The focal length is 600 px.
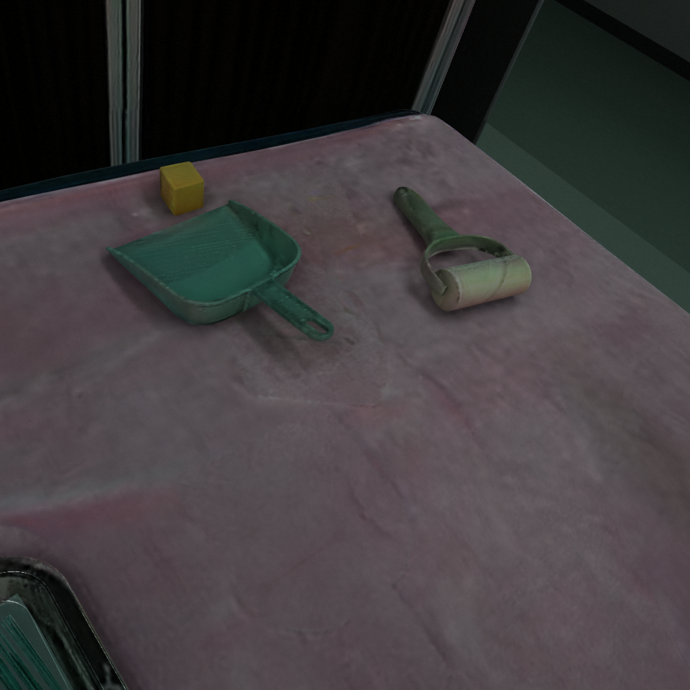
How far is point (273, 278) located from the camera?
1.702ft

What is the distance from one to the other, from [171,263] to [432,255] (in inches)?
10.35

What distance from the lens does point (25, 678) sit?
0.313 metres

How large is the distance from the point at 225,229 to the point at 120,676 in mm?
397

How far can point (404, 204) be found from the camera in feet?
2.229

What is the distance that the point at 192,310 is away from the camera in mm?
490

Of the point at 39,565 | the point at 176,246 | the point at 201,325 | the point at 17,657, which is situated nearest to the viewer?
the point at 17,657

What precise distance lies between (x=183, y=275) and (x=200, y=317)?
0.059 m

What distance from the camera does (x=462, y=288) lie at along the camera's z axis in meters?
0.571

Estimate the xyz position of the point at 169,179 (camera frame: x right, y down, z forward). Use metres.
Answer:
(-0.167, -0.158, 0.571)

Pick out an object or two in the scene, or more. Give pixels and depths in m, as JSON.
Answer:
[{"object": "pale green rectangle", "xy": [34, 633], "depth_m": 0.329}, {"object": "green dustpan", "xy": [246, 251], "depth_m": 0.577}, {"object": "yellow cube", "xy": [186, 183], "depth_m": 0.574}, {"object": "green brush", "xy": [50, 683], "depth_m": 0.313}]

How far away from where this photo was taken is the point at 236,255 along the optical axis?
570 millimetres

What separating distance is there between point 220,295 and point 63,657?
0.983 feet

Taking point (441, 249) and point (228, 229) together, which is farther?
point (441, 249)

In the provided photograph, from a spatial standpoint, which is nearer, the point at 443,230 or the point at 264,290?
the point at 264,290

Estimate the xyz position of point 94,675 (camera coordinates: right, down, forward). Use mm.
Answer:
(-132, 174, 315)

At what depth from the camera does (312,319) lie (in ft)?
1.631

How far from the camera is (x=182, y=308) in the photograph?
492mm
